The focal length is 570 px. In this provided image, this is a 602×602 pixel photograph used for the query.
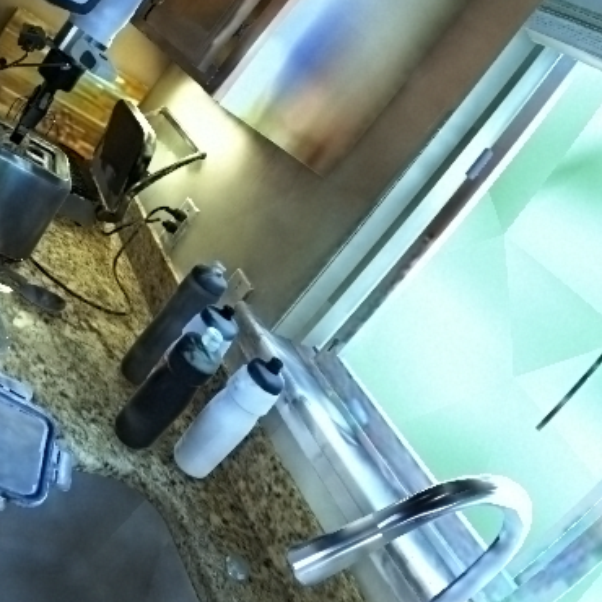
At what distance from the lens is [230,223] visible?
3.858 ft

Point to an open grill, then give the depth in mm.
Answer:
[124, 140], 1324 mm

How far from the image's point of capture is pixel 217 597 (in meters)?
0.681

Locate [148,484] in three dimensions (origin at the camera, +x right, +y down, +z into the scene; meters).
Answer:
(-0.218, 0.270, 0.785)

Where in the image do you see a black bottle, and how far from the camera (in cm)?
[130, 427], 79.5 cm

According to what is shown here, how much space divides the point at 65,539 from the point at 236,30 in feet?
2.820

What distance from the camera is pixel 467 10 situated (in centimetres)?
92.3

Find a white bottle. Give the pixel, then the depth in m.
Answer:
[205, 454], 0.841 m

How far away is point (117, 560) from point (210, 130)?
0.992m

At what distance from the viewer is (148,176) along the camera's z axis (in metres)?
1.281

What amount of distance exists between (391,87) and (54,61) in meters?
0.587

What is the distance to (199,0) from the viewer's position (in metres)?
0.926

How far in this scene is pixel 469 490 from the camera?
1.425ft

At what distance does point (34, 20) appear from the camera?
133.7 centimetres

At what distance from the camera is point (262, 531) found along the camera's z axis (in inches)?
33.38

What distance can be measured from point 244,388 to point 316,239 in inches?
12.55

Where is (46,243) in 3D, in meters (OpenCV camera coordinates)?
(-0.541, -0.117, 1.126)
